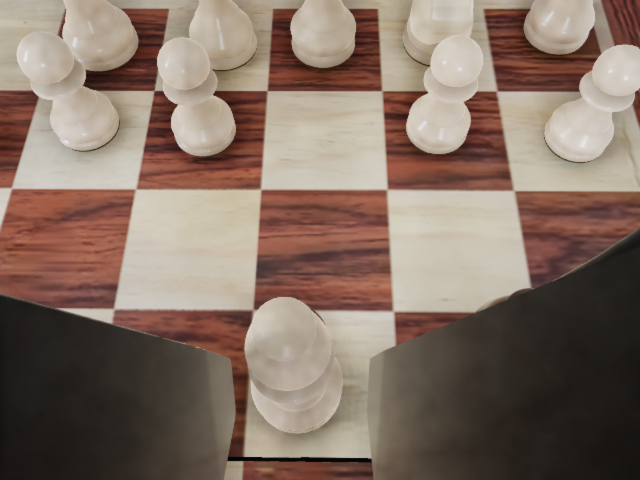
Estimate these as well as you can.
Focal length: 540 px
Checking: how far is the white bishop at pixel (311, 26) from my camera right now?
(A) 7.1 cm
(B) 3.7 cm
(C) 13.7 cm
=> C
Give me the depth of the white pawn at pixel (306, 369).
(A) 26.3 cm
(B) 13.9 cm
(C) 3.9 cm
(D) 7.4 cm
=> D
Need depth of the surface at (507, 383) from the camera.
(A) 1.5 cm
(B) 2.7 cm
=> B
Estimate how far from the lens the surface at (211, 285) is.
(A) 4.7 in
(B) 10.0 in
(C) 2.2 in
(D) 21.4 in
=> A
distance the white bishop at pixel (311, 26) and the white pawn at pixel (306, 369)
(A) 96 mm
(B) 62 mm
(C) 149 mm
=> A
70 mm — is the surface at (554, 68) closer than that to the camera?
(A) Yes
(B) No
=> B
